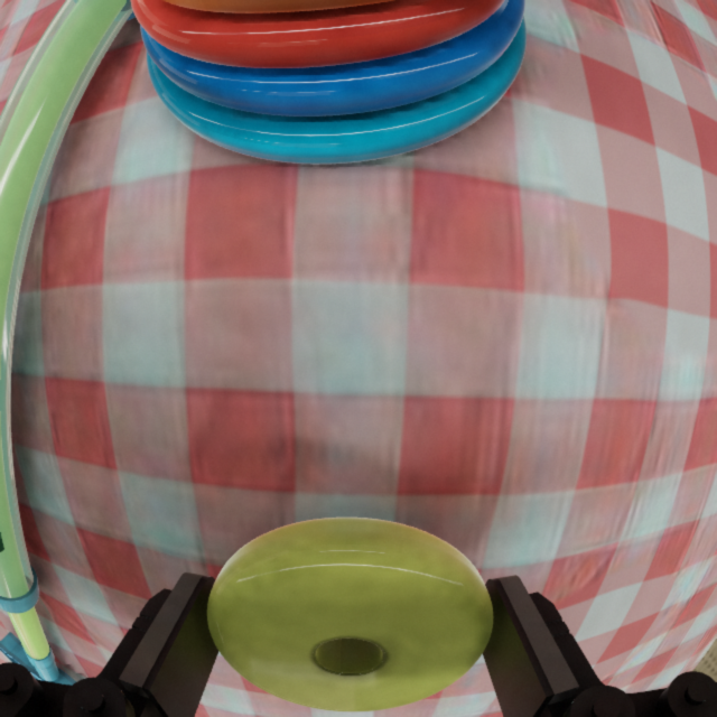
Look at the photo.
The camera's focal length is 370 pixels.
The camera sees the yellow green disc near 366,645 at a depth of 70 millimetres.
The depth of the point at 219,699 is 122 millimetres.
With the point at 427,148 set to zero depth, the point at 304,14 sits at -42 millimetres.
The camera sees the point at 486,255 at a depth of 91 millimetres.
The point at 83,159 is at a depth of 86 millimetres.
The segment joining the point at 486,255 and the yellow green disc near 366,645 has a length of 105 millimetres.
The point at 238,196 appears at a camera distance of 89 millimetres.
